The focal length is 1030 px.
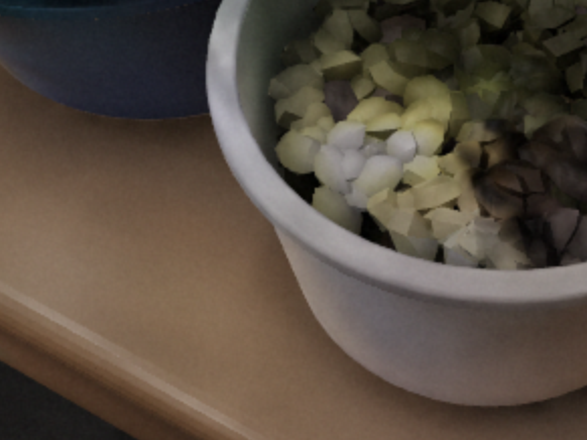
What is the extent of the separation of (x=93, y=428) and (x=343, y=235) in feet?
3.814

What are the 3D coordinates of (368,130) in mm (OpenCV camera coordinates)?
(12, -14, 159)

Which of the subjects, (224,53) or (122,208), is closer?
(224,53)

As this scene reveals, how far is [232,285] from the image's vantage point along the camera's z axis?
7.64 inches

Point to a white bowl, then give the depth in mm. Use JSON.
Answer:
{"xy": [422, 338], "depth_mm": 146}

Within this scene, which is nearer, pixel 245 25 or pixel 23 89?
pixel 245 25

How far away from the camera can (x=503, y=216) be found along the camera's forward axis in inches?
5.72

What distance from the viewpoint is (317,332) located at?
187mm

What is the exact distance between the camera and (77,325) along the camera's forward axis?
194 mm

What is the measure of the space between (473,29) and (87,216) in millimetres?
87

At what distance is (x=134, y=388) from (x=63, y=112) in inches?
2.63

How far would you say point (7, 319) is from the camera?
0.654 ft

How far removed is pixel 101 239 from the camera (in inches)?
8.00

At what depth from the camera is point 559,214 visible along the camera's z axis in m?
0.143

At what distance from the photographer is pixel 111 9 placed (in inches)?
6.64

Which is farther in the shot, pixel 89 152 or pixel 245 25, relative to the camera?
pixel 89 152

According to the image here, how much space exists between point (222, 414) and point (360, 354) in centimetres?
2.8

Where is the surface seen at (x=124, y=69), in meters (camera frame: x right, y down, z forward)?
(-0.031, -0.028, 0.192)
